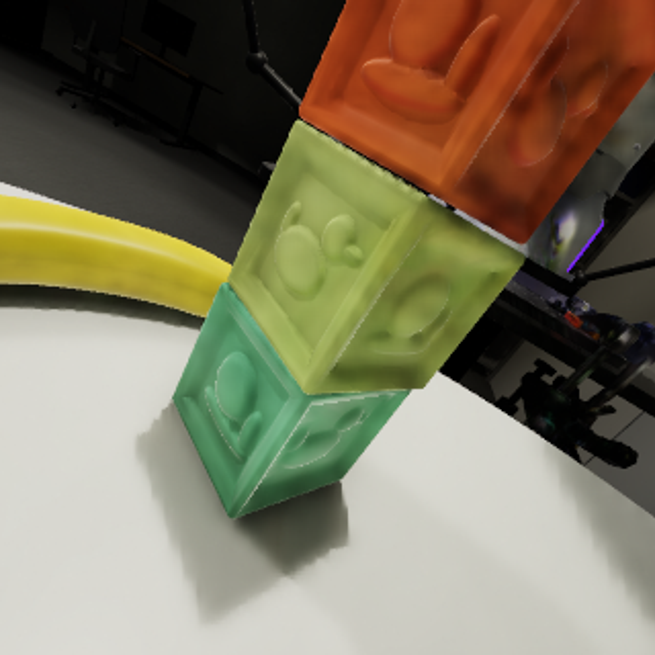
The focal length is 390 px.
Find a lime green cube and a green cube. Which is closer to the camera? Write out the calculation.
Lime green cube: at (340, 320), depth ≈ 8.9 cm
Green cube: at (252, 428), depth ≈ 11.7 cm
Compare the depths: 8.9 < 11.7
Closer: lime green cube
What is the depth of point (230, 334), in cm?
13.0
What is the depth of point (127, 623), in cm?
8.9
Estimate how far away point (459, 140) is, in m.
0.075
